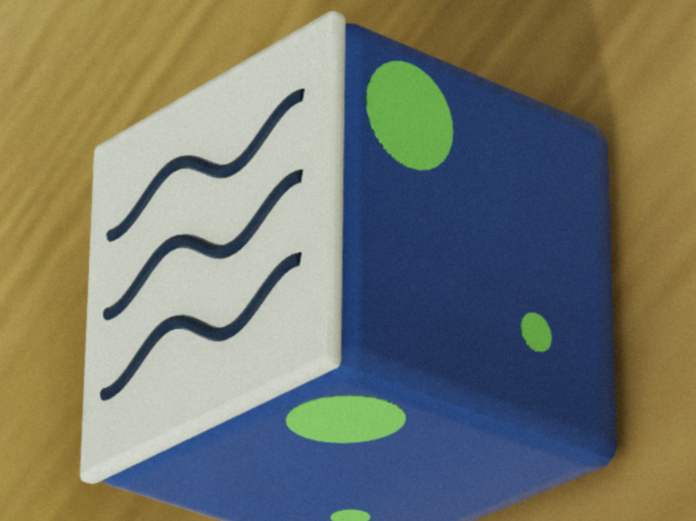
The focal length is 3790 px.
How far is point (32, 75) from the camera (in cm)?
70.2
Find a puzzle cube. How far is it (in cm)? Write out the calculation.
Pixel: (359, 230)
Edges: (88, 275), (611, 298)
Apparent size = sqrt((611 - 88)^2 + (298 - 275)^2) = 524 px
True size: about 7.7 cm
Depth = focal length * true size / apparent size = 3790 * 7.7 / 524 = 55.7 cm
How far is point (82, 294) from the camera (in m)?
0.668
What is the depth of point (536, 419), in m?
0.534
